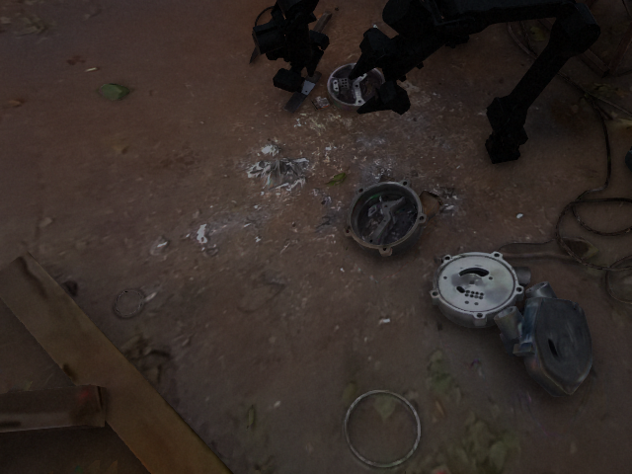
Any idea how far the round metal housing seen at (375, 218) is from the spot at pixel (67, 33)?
1.09 meters.

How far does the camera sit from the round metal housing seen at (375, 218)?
1.39 meters.

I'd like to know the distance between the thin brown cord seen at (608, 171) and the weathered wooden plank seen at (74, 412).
1.24 meters.

